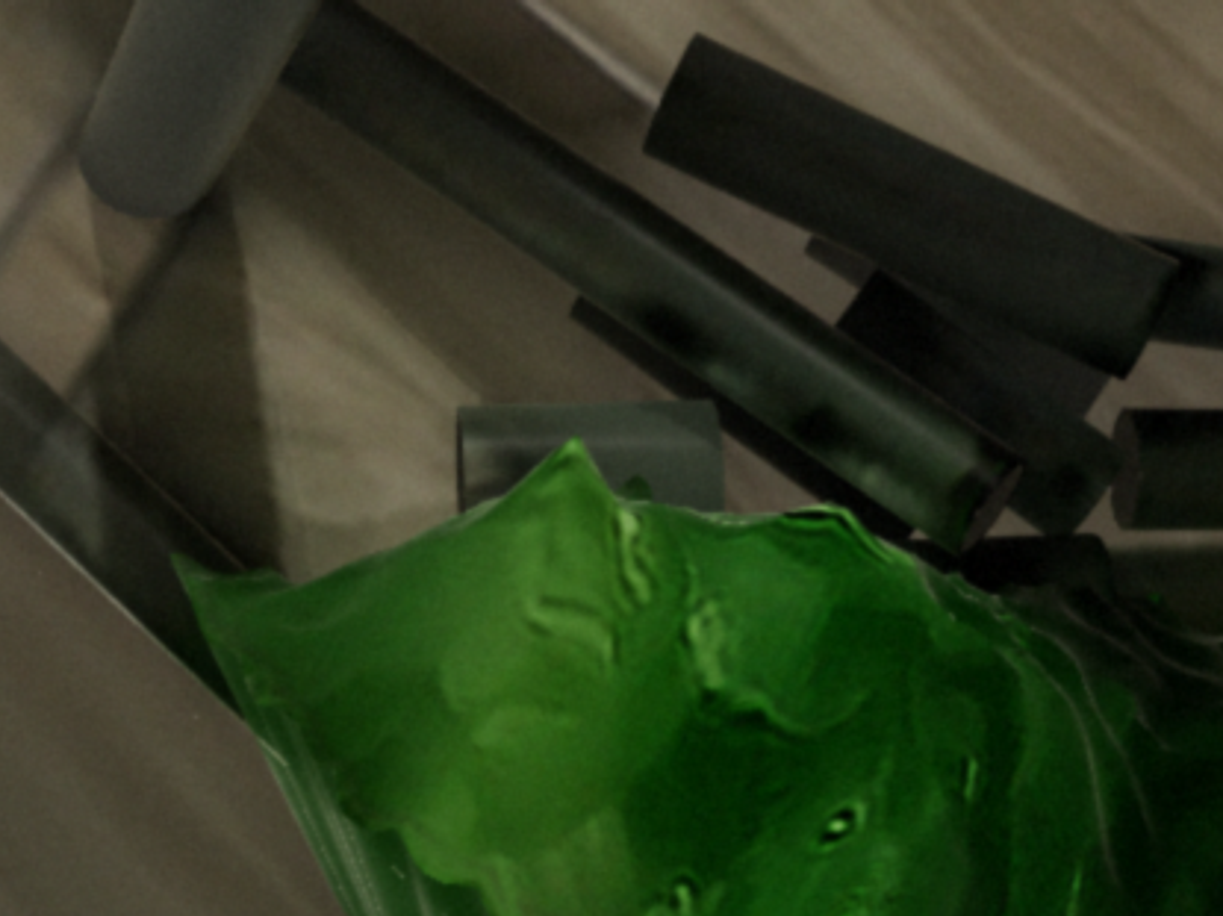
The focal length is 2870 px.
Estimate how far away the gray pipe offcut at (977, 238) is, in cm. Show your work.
Real size: about 12.2 cm
Opposite edges: (665, 91), (1157, 323)
Size in pixels = sqrt((1157 - 665)^2 + (323 - 91)^2) = 544 px
Distance from the camera = focal length * real size / size in pixels = 2870 * 12.2 / 544 = 64.4 cm
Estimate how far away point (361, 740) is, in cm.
54.4
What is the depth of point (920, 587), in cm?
56.2
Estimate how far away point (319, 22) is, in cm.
64.8
